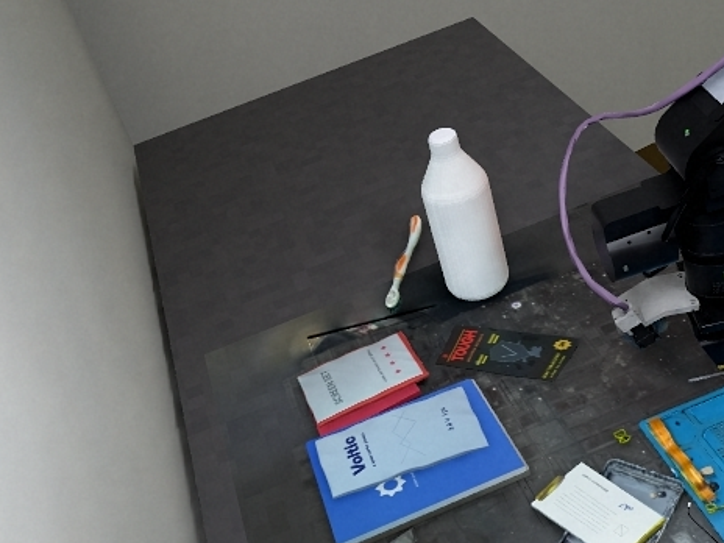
Prompt: Does the white phone battery at pixel (592, 518) sit beyond the 30 cm mark from the camera?
Response: Yes.

Prompt: How far is the blue notebook at pixel (401, 495) from where the picture was taken? (Unit: centimetres) Digits only.
Response: 94.6

Prompt: camera distance: the surface at (638, 21) less than the surface at (128, 156)?
Response: No.

